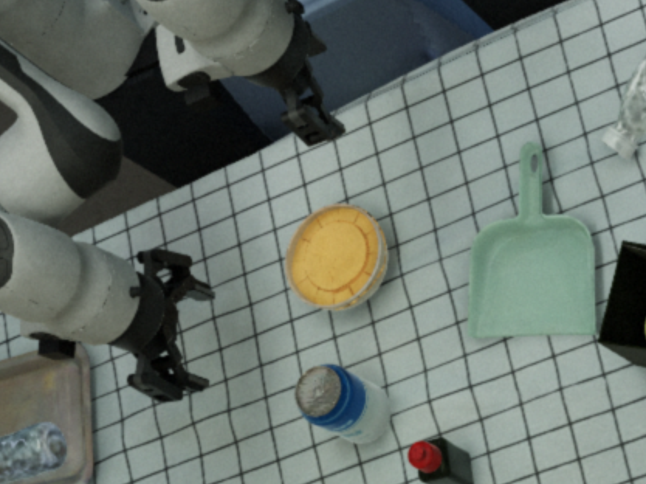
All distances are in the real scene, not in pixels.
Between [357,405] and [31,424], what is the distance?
47.9 cm

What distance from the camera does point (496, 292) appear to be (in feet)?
6.826

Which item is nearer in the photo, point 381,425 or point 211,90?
point 211,90

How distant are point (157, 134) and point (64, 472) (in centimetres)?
48.1

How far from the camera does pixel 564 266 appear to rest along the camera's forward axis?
6.728 ft

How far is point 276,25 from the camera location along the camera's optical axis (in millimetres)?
1759

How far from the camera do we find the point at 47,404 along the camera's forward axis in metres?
2.323

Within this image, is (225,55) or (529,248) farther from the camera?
(529,248)

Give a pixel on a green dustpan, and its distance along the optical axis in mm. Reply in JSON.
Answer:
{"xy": [516, 286], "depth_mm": 2071}

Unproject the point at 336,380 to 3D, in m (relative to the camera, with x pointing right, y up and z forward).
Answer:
(0.014, -0.141, 2.018)

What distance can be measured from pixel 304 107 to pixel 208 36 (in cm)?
15.4

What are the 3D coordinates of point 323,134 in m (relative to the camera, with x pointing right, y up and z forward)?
(0.000, 0.101, 1.863)

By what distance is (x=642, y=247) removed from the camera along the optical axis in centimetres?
191.0

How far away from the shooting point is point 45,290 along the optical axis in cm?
176.8

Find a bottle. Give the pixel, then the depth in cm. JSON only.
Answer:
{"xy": [5, 461], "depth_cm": 226.1}

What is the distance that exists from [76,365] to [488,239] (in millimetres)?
533

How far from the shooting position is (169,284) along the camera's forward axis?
1.982m

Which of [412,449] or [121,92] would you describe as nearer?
[412,449]

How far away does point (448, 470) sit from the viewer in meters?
1.970
